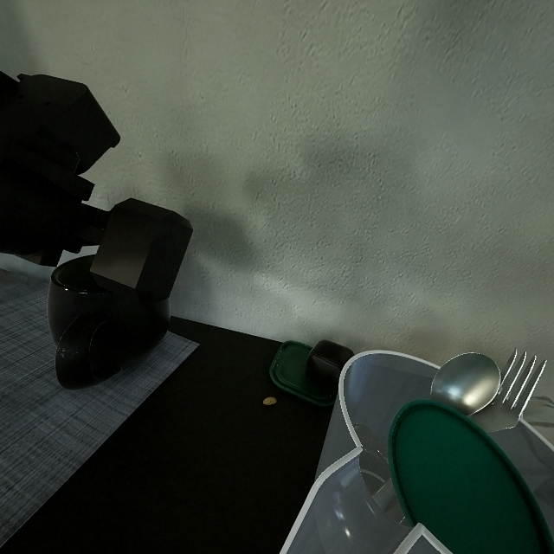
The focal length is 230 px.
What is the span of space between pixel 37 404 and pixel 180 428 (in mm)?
128

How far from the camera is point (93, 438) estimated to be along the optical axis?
0.191m

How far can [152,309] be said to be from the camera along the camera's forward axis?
22.7 cm

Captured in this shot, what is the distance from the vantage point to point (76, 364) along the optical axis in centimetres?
17.2

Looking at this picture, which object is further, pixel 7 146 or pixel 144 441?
pixel 144 441

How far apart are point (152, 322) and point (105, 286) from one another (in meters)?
0.097

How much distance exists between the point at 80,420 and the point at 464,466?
29.4 cm

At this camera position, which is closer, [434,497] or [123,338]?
[434,497]

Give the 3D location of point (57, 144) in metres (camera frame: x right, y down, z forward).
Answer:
(-0.125, -0.076, 0.129)

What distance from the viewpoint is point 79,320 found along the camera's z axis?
0.605 ft

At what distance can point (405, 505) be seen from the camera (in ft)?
0.378

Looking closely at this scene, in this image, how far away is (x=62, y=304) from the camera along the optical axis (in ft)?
0.624

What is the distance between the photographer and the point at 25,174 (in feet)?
0.403

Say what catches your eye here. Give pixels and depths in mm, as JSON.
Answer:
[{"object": "silver fork", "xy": [500, 419], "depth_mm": 157}, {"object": "silver spoon", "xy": [467, 382], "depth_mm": 172}]

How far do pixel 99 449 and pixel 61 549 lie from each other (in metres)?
0.055

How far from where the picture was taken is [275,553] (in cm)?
15.6

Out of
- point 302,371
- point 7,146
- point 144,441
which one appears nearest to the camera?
point 7,146

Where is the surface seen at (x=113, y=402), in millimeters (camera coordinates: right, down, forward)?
(-158, 122, 220)
